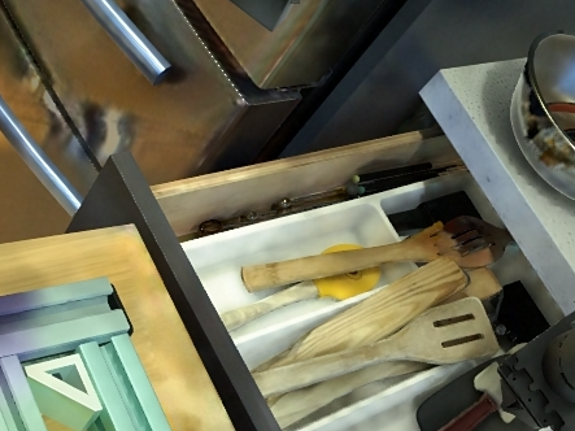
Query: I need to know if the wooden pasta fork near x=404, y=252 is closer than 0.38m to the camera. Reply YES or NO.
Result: NO
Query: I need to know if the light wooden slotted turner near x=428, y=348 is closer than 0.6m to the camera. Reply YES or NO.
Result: NO
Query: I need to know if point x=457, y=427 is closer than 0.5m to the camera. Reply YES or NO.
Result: NO
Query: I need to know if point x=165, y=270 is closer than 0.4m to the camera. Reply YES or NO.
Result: NO
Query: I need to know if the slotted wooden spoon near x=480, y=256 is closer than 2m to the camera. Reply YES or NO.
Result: YES
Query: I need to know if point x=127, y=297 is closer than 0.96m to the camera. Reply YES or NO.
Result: YES
